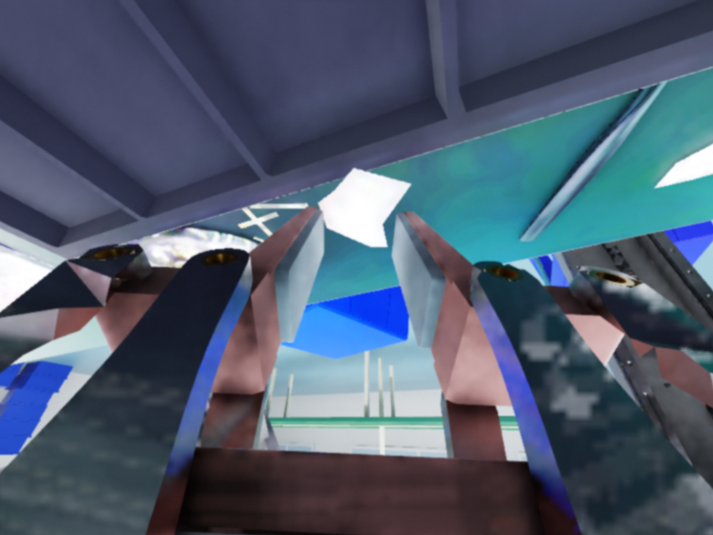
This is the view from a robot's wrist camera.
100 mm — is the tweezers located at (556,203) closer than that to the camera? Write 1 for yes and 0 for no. 0
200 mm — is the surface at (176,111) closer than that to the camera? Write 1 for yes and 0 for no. 1
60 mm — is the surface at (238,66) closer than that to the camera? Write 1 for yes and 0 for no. 0
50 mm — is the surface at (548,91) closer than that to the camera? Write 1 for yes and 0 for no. 0
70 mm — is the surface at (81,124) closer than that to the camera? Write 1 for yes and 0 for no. 0
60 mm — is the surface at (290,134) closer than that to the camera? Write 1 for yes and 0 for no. 0
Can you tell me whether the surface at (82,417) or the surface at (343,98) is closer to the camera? the surface at (82,417)
